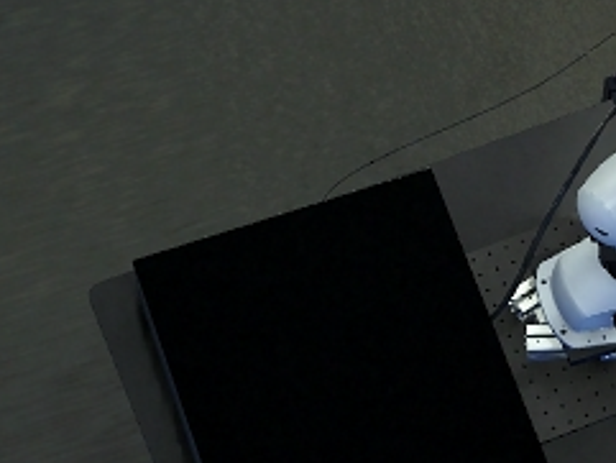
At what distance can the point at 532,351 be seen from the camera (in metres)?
4.312

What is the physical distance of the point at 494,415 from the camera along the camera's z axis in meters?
4.188

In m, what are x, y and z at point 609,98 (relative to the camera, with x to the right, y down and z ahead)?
(0.439, -0.193, 4.542)

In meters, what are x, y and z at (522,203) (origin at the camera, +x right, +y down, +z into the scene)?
(0.307, -0.040, 4.459)

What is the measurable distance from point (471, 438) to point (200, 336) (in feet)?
1.304

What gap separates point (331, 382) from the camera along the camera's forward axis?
4217 millimetres

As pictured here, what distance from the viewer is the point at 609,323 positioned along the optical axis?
14.035 feet

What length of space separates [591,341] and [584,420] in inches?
4.38

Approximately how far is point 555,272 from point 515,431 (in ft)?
0.810

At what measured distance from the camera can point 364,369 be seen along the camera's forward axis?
166.30 inches

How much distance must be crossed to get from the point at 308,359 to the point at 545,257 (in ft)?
1.238

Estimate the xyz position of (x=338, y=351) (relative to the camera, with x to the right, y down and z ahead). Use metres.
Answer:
(0.042, 0.163, 4.237)

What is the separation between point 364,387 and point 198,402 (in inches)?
8.87

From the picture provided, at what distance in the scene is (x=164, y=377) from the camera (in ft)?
14.288

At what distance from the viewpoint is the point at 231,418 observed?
4198 millimetres

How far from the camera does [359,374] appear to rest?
4.221 m

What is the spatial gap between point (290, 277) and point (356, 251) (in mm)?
99

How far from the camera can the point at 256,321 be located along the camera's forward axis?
13.979ft
